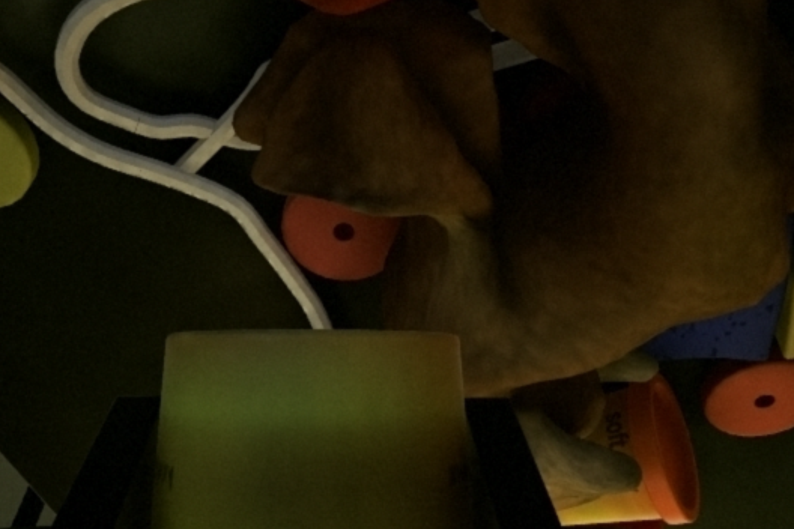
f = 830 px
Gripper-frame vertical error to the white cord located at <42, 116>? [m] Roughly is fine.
It's 0.03 m up in the gripper's frame.

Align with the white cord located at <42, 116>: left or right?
It's left for the white cord located at <42, 116>.

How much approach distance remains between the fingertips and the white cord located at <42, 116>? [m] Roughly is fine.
0.13 m from the fingertips.

